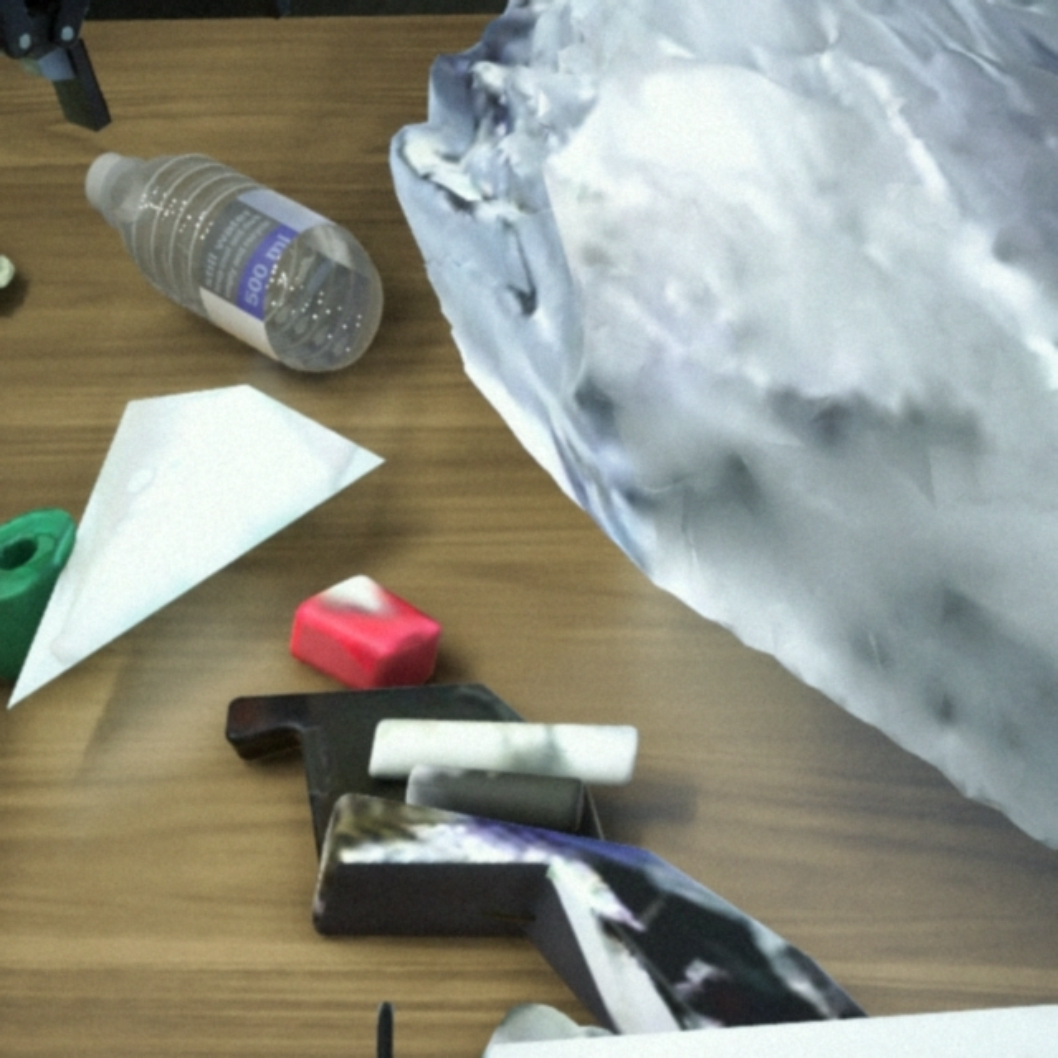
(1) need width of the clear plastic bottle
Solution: ~5.6 cm
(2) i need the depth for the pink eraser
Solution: ~114.6 cm
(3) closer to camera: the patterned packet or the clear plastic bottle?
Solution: The patterned packet
